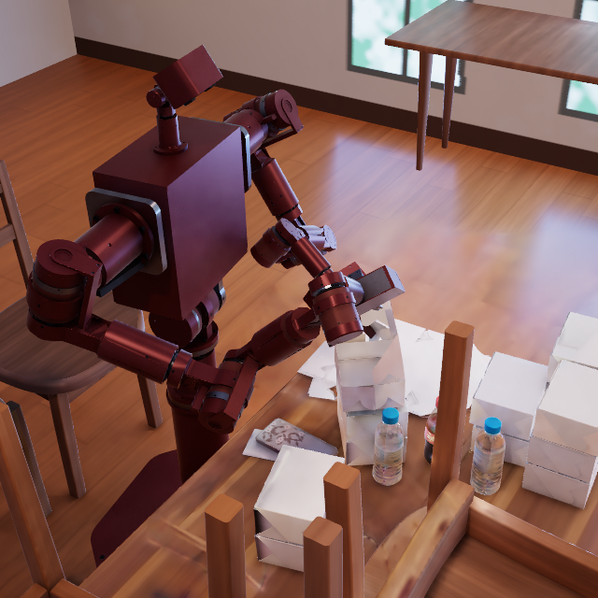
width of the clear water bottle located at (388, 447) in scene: 0.05 metres
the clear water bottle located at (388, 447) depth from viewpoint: 1.70 metres
